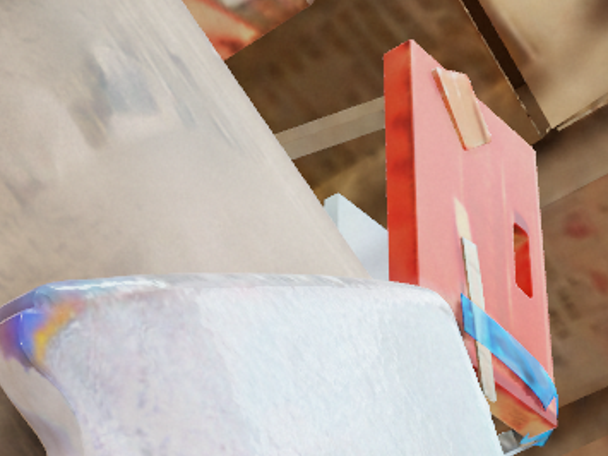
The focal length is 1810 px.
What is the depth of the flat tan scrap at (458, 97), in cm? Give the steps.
True size ≈ 8.3 cm
Opposite edges: (447, 70), (478, 145)
Apparent size = √((478 - 447)² + (145 - 70)²) = 81 px
Depth = focal length × true size / apparent size = 1810 × 8.3 / 81 = 185.5 cm
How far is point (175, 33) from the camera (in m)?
0.98
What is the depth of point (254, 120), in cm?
101.6
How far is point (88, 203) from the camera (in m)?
0.88
